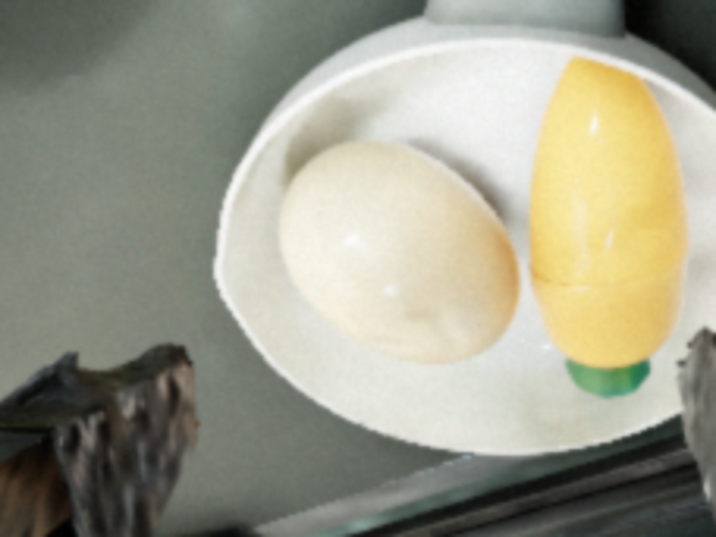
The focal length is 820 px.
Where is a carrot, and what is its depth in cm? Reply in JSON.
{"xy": [635, 252], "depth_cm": 16.2}
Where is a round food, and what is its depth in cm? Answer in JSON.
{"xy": [450, 262], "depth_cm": 16.1}
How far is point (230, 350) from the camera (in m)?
0.238
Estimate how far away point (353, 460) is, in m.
0.276
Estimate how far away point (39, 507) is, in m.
0.075
